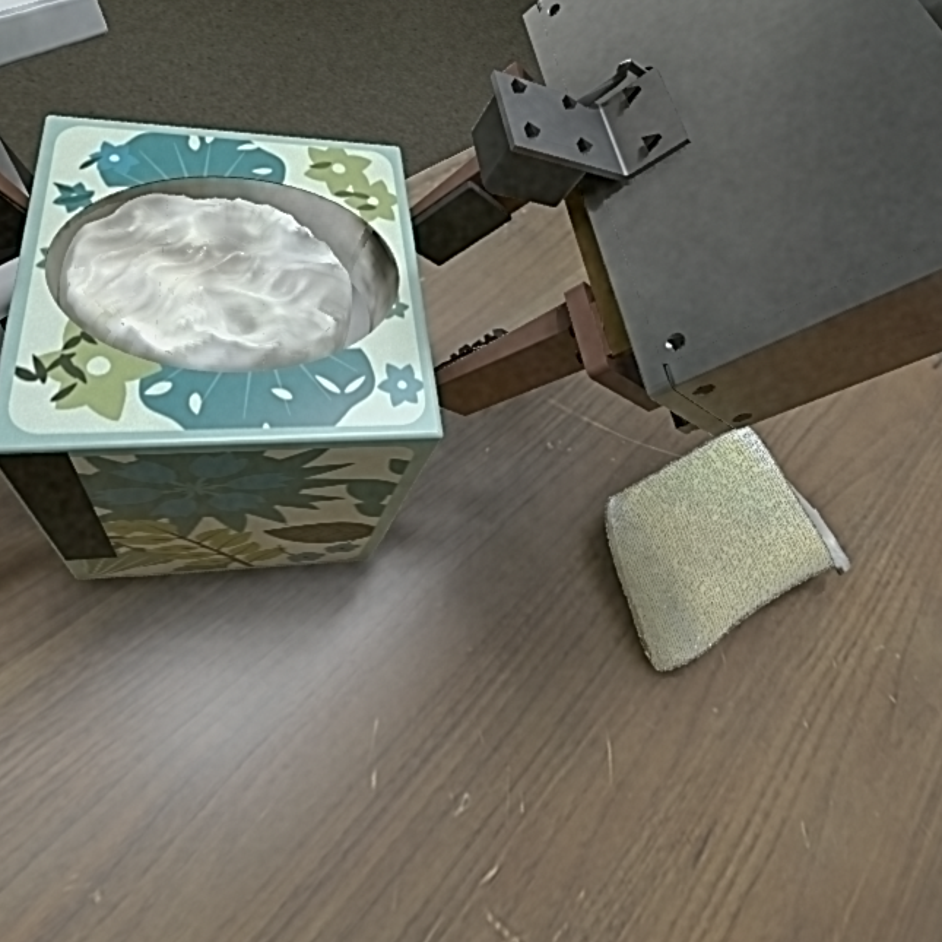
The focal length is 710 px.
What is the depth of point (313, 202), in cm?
23.3
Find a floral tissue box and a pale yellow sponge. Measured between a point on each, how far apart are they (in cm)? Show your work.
Floral tissue box: at (108, 416), depth ≈ 17.6 cm
Pale yellow sponge: at (711, 571), depth ≈ 31.8 cm
Offset across the image ≈ 21.9 cm
Depth offset = 31.8 − 17.6 = 14.2 cm
Straight-line distance = √(offset across the image² + depth offset²) = √(21.9² + 14.2²) = 26.1 cm
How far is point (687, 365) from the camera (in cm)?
16.0
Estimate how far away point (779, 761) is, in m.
0.306
